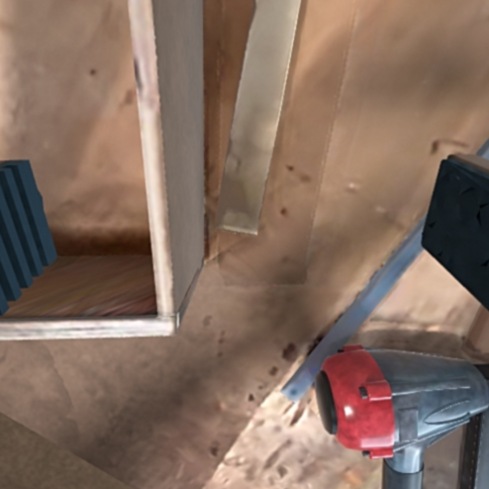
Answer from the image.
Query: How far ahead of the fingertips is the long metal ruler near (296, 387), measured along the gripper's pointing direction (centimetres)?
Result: 21 centimetres
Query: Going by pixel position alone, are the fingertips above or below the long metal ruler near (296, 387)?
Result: Above
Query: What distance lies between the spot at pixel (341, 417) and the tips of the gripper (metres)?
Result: 0.34 metres
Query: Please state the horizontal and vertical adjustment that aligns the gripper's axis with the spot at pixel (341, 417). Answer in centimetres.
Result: Right by 10 centimetres, down by 30 centimetres
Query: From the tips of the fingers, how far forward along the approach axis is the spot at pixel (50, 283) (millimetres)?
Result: 172 millimetres
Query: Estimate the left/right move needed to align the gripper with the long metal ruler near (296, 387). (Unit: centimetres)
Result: Right by 7 centimetres
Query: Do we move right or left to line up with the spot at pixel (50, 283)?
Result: Left
